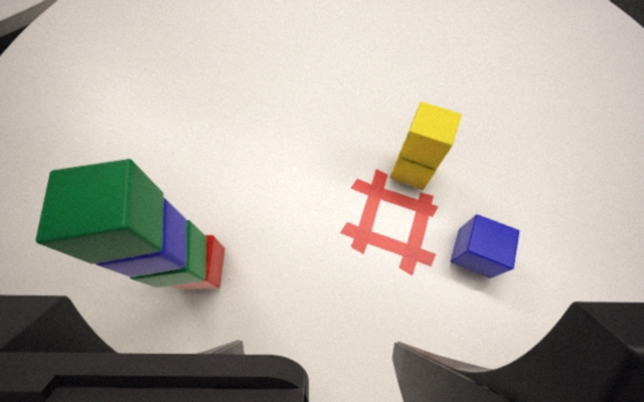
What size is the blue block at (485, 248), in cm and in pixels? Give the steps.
True size ≈ 6.7 cm
Edge pixels: (477, 273), (496, 221)
Size in pixels = sqrt((496 - 477)^2 + (273 - 221)^2) = 55 px
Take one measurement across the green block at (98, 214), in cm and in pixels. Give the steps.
True size ≈ 6.8 cm
Edge pixels: (91, 163), (106, 261)
Size in pixels = sqrt((106 - 91)^2 + (261 - 163)^2) = 99 px
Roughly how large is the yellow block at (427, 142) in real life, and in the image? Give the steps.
True size ≈ 6.7 cm
Edge pixels: (421, 163), (440, 107)
Size in pixels = sqrt((440 - 421)^2 + (163 - 107)^2) = 59 px
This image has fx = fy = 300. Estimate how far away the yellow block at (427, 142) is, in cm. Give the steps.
Depth = focal length * true size / size in pixels = 300 * 6.7 / 59 = 34.1 cm
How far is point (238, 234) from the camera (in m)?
0.38
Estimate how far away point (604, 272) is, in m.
0.37
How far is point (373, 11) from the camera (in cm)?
58.4
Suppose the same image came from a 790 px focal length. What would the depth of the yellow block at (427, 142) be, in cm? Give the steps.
Depth = focal length * true size / size in pixels = 790 * 6.7 / 59 = 89.7 cm
